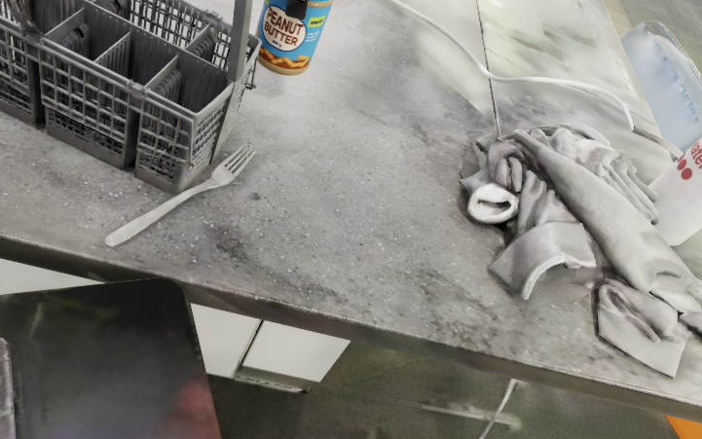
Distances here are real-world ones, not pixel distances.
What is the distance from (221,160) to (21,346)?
0.925 ft

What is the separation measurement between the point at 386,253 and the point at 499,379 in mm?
1307

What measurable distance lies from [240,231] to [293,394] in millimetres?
1043

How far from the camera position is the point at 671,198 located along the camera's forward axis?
816mm

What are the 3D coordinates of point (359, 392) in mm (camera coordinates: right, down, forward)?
(24, 475, 1624)

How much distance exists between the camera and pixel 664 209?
0.827m

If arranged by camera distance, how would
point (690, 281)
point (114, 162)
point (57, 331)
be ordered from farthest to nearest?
point (690, 281), point (114, 162), point (57, 331)

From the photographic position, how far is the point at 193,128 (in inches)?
21.20

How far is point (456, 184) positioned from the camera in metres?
0.782

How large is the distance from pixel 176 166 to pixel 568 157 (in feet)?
1.551

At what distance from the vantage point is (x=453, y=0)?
1111 millimetres

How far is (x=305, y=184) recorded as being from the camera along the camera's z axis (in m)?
0.686

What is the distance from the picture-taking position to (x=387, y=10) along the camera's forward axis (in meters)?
1.001

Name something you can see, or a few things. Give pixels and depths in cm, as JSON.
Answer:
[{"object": "grey cutlery basket", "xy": [162, 90], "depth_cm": 56.4}, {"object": "grey cloth", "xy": [563, 235], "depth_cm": 70.0}, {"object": "silver fork", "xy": [148, 219], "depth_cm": 57.5}]

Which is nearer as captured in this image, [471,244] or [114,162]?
[114,162]

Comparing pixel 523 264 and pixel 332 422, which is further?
pixel 332 422

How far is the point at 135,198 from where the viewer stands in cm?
59.2

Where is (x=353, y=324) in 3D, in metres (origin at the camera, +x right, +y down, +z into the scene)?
(0.003, 0.106, 0.598)
